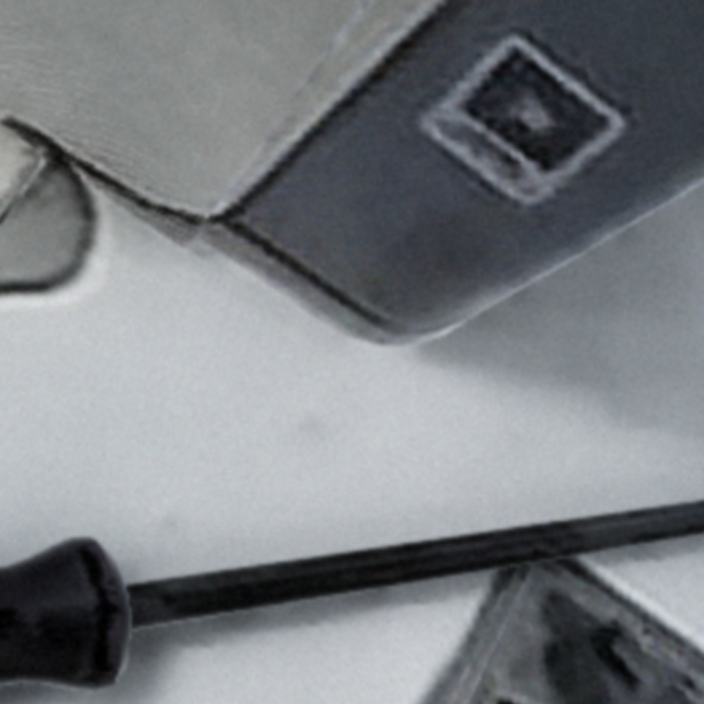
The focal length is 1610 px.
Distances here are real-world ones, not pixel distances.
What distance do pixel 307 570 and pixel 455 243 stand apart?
0.04 m

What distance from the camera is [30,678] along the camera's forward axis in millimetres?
176

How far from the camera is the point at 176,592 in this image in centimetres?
18.5

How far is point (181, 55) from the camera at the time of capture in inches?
7.19

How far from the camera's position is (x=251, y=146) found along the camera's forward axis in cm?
19.1

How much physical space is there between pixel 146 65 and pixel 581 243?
0.05m

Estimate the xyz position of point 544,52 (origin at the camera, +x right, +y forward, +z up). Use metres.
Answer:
(0.018, 0.159, 0.028)

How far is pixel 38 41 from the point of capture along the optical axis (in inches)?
7.59

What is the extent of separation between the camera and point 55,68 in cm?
19.6

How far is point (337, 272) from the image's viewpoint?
0.21 m

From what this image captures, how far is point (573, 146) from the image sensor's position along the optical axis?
0.547 ft

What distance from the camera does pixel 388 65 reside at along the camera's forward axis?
0.17 meters

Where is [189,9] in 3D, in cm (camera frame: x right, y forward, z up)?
(-1.7, 17.5, 3.6)

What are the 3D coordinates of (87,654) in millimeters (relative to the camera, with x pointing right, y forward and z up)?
(-29, 174, -33)
